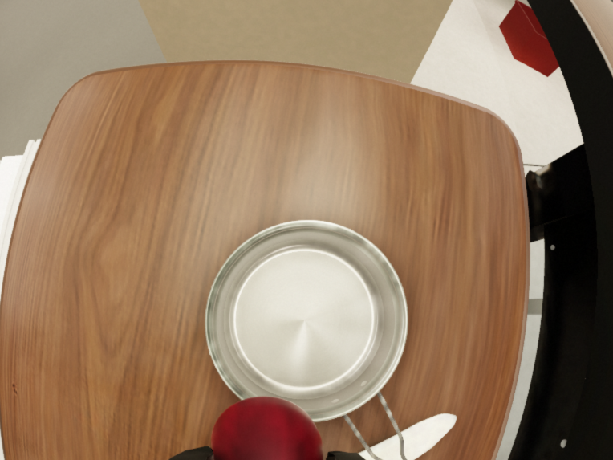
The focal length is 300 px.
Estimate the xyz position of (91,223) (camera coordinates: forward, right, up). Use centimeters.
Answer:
(16.1, -13.9, 0.7)

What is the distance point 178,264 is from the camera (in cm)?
16.0

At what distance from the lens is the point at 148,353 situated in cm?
14.6

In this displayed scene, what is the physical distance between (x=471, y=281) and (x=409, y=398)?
0.270ft

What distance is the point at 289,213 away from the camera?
0.172 m

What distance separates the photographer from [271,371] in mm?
150

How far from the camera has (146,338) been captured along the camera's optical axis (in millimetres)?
148

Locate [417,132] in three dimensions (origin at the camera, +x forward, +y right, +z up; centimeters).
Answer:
(19.4, 7.8, 6.8)

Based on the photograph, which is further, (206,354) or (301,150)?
(301,150)

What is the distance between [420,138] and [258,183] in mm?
114

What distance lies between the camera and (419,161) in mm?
189

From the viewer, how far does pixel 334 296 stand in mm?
162

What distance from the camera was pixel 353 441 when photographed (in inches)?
5.70

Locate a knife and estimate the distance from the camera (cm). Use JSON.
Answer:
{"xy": [425, 440], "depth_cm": 14.5}

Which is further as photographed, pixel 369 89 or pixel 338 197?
pixel 369 89

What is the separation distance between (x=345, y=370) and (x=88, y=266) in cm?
16.9

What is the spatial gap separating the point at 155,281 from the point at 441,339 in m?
0.175
